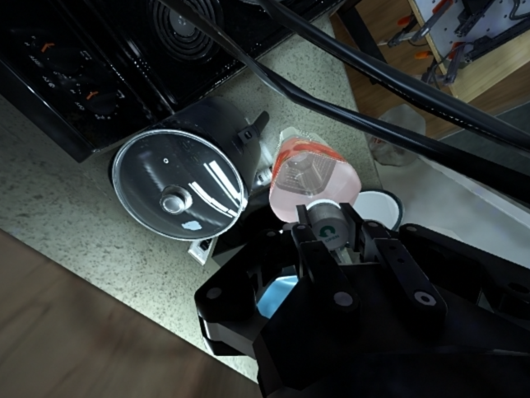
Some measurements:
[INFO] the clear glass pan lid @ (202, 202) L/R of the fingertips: left
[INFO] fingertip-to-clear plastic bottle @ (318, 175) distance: 3.4 cm
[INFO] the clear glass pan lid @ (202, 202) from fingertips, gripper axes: left: 19.5 cm / down: 7.9 cm / forward: 22.1 cm
